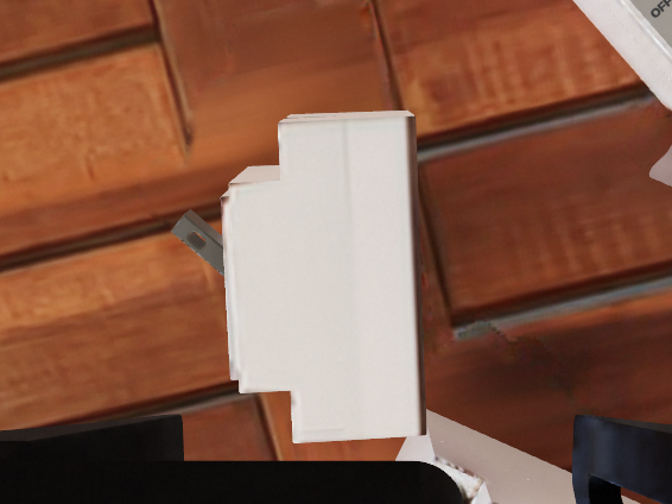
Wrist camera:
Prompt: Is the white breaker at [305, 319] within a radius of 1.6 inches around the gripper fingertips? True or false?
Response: False.

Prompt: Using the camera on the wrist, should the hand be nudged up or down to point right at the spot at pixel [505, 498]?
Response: That's a move down.

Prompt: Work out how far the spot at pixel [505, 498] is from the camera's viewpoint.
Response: The camera is 9.5 inches from the spot at pixel [505, 498].

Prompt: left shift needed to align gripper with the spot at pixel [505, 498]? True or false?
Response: False.

